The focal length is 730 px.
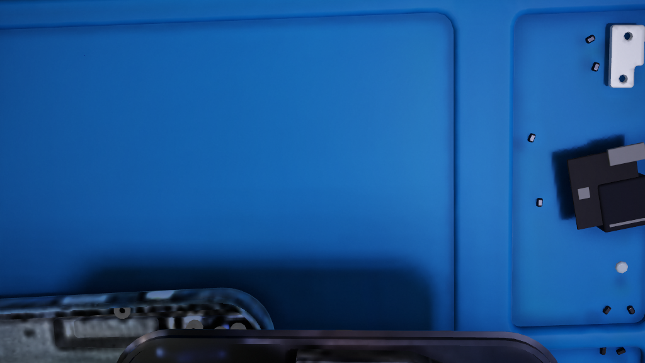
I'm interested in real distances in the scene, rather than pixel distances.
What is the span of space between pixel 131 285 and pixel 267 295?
1.01 inches

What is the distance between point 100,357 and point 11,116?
48 millimetres

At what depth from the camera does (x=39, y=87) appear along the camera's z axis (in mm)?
132

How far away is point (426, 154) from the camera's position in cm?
13.4

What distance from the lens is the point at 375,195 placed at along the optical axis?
0.135 meters

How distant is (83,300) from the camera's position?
135 mm

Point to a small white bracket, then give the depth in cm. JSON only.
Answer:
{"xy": [623, 59], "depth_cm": 12.9}

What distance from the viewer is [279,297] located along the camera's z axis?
139 mm

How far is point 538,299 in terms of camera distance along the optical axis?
0.140 m

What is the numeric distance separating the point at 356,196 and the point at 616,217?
0.153ft

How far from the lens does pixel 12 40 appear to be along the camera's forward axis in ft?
0.430

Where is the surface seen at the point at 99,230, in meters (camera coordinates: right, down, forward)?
(-0.042, 0.009, 0.137)

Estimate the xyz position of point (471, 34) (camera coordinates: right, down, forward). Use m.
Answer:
(0.026, -0.026, 0.129)

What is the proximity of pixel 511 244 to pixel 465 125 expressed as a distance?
2.4cm

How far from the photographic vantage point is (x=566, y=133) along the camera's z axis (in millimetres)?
134
